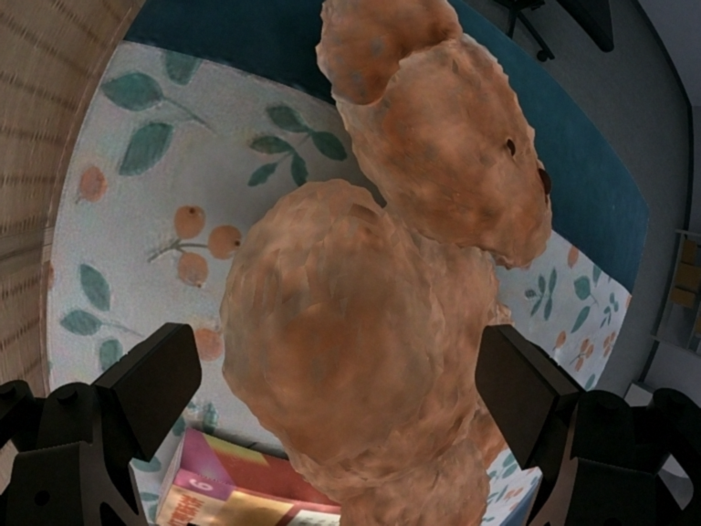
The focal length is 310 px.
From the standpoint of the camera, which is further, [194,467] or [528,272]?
[528,272]

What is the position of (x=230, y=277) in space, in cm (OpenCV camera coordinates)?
(-3.7, 0.4, 9.2)

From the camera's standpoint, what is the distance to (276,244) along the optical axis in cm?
9.1

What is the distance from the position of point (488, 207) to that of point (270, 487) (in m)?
0.240

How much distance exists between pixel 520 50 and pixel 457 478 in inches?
14.02

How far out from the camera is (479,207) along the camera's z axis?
120 mm

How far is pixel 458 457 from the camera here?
0.143 meters

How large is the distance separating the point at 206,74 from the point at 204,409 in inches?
9.40

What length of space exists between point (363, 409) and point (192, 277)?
151 mm

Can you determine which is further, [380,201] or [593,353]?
[593,353]

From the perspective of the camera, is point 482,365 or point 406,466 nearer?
point 482,365

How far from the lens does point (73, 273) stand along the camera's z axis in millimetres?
154

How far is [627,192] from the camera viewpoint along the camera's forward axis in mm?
319

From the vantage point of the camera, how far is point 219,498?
17.0 centimetres

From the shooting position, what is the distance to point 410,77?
0.390ft

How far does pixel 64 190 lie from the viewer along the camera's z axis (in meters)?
0.142

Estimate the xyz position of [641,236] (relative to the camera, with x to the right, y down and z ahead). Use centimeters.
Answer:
(48.7, -4.5, 35.5)
